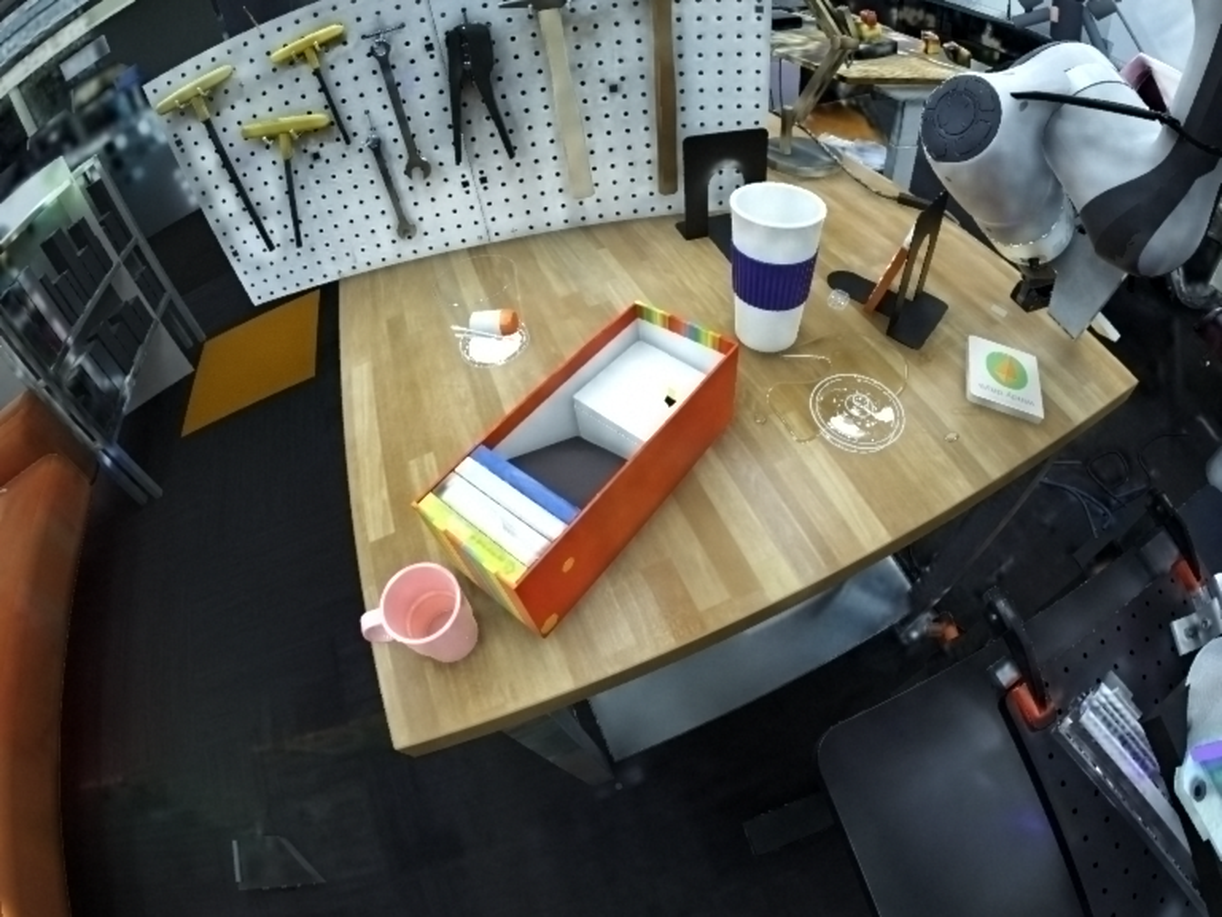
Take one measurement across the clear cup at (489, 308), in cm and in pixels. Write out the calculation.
True size: about 8.4 cm
Edge pixels: (448, 328), (521, 294)
Apparent size = sqrt((521 - 448)^2 + (328 - 294)^2) = 81 px
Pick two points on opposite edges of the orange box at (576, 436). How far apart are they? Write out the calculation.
True size: about 14.0 cm
Edge pixels: (528, 394), (658, 508)
Apparent size = sqrt((658 - 528)^2 + (508 - 394)^2) = 173 px
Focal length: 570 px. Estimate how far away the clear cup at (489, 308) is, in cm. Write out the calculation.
Distance = focal length * true size / apparent size = 570 * 8.4 / 81 = 59.1 cm
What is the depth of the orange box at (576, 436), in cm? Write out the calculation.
Distance = focal length * true size / apparent size = 570 * 14.0 / 173 = 46.1 cm
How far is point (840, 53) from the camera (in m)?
0.69
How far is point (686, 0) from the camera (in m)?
0.52
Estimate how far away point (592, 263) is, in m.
0.71
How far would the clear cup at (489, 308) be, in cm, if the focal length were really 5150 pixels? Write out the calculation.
Distance = focal length * true size / apparent size = 5150 * 8.4 / 81 = 534.1 cm
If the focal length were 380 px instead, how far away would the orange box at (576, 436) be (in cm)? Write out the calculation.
Distance = focal length * true size / apparent size = 380 * 14.0 / 173 = 30.8 cm
